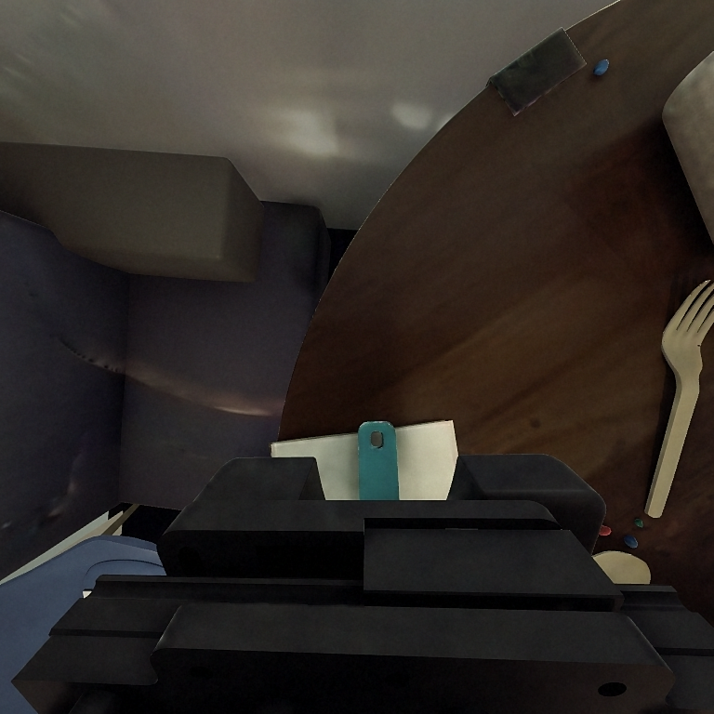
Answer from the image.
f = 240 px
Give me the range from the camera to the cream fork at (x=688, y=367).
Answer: Roughly 0.148m from the viewpoint.
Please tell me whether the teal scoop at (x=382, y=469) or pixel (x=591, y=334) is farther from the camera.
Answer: Pixel (x=591, y=334), it's more distant.
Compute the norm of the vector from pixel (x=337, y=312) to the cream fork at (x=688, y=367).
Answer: That's roughly 0.223m.
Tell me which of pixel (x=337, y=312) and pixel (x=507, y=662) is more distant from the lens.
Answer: It's pixel (x=337, y=312).
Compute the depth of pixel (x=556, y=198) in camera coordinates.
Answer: About 0.152m from the camera.
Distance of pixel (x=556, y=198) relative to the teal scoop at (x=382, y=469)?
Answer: Around 0.201m.
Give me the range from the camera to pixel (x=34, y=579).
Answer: It's 0.840m away.
